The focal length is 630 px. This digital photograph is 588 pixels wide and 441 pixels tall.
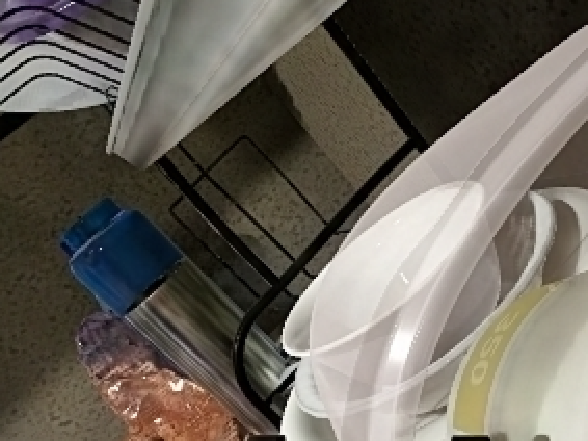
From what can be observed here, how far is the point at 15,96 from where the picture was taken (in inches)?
14.91

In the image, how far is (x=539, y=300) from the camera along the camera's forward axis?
152 millimetres

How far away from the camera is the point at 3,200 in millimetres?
836

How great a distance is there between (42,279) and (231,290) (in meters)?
0.238

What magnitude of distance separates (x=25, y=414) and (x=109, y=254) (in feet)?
1.157

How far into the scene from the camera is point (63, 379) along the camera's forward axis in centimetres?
85.0

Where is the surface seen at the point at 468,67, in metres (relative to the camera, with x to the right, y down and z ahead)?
(0.137, -0.118, 0.491)

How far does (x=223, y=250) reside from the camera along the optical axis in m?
0.895

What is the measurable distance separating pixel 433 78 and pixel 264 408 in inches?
12.07

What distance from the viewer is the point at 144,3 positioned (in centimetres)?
17.9

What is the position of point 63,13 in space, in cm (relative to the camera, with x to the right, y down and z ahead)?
(-9.6, -8.6, 28.9)

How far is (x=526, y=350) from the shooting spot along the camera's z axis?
0.137 meters

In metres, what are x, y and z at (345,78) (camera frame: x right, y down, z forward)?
(0.058, -0.150, 0.685)

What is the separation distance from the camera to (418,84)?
22.48 inches

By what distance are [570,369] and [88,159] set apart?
0.813m

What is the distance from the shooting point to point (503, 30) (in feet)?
1.402
